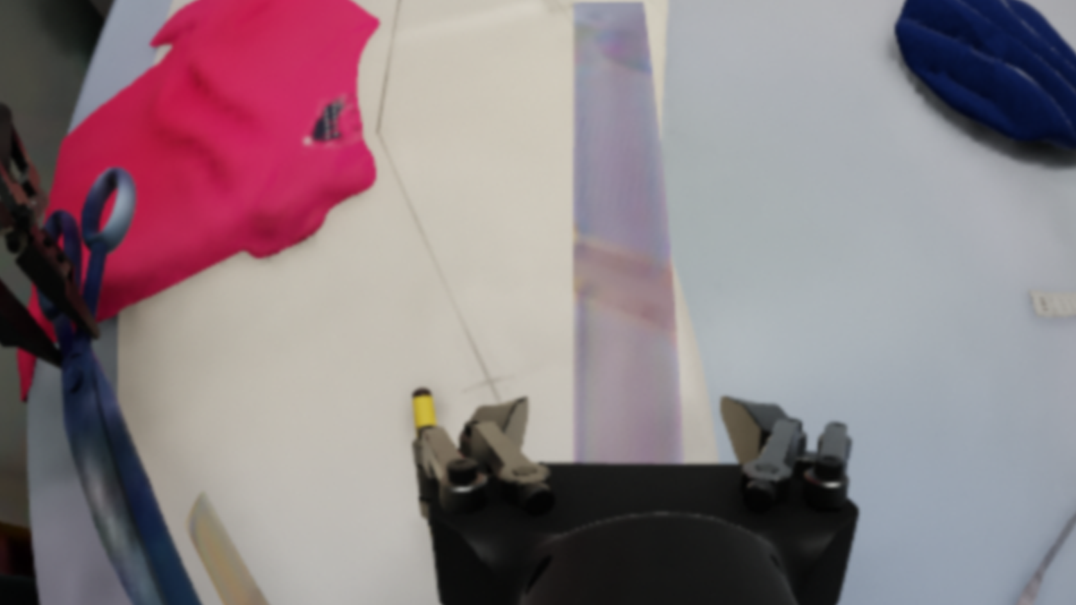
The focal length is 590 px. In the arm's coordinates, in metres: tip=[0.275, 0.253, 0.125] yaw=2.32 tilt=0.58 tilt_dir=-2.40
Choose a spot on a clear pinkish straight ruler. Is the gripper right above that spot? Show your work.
Clear pinkish straight ruler: pixel (610, 123)
Spot straight below the gripper: (620, 430)
Offset right in the image ≈ -0.001 m
Offset up in the image ≈ 0.190 m
Image right, in the arm's axes = (cos(yaw), sin(yaw)) = (cos(2.32), sin(2.32)) = (-0.681, 0.732)
Image up, in the arm's axes = (-sin(yaw), cos(yaw)) = (-0.732, -0.681)
Move = offset right · image right + offset up · image up = -0.001 · (-0.681, 0.732) + 0.190 · (-0.732, -0.681) = (-0.138, -0.130) m
Target = tip + move = (0.275, 0.253) + (-0.138, -0.130) = (0.137, 0.123) m
Distance to move = √((-0.138)² + (-0.130)²) = 0.190 m
Lined up (within 0.02 m)? 0.190 ≥ 0.02, so no
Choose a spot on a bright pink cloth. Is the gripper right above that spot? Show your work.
Bright pink cloth: pixel (277, 109)
Spot straight below the gripper: (620, 430)
Offset right in the image ≈ -0.232 m
Offset up in the image ≈ 0.226 m
Image right, in the arm's axes = (cos(yaw), sin(yaw)) = (cos(2.32), sin(2.32)) = (-0.681, 0.732)
Image up, in the arm's axes = (-sin(yaw), cos(yaw)) = (-0.732, -0.681)
Move = offset right · image right + offset up · image up = -0.232 · (-0.681, 0.732) + 0.226 · (-0.732, -0.681) = (-0.007, -0.324) m
Target = tip + move = (0.275, 0.253) + (-0.007, -0.324) = (0.268, -0.071) m
Distance to move = √((-0.007)² + (-0.324)²) = 0.324 m
Lined up (within 0.02 m)? 0.324 ≥ 0.02, so no
